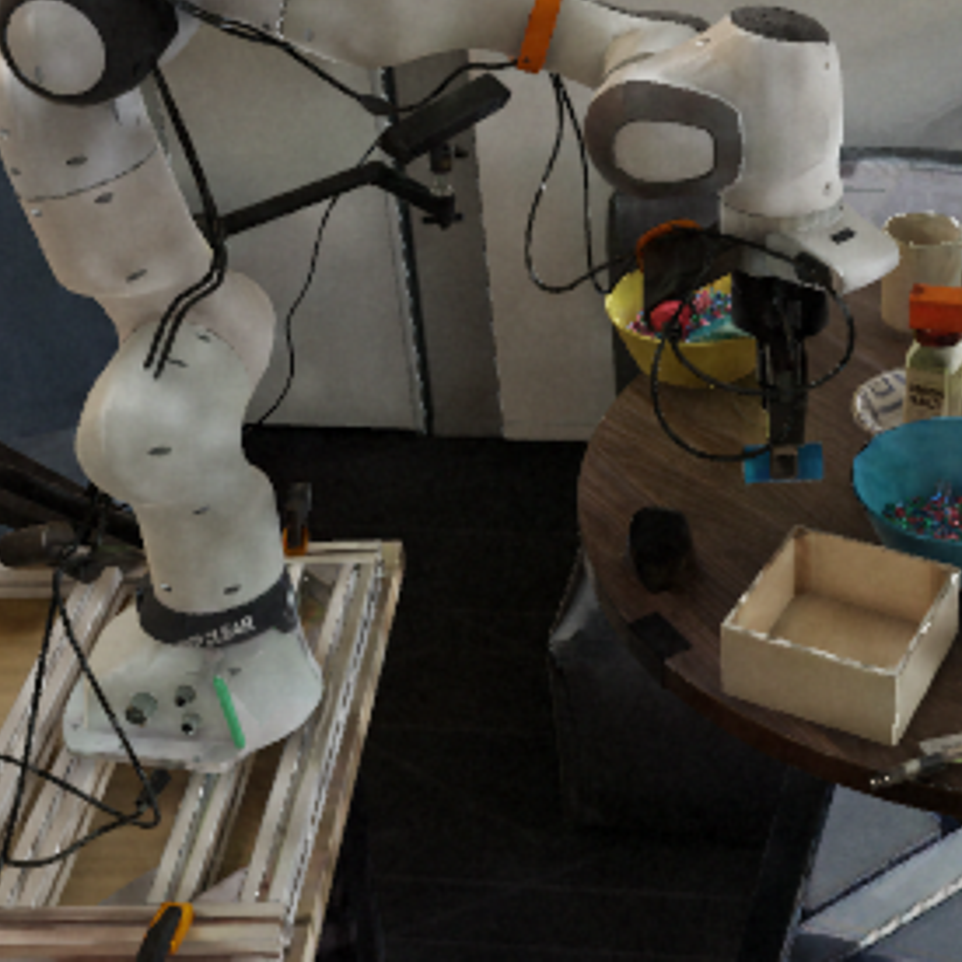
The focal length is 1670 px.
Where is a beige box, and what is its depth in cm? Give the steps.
Pixel: (851, 620)
Edge pixels: (738, 598), (940, 661)
Span in the image = √((940 − 738)² + (661 − 598)²) = 212 px
Real span ≈ 15.2 cm
Distance from the camera = focal length × real span ÷ span in the image = 1670 × 15.2 ÷ 212 = 119.7 cm
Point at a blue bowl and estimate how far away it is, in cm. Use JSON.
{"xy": [904, 456], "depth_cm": 137.6}
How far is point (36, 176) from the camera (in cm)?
121.3
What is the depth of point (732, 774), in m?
2.352
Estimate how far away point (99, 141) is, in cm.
121.3
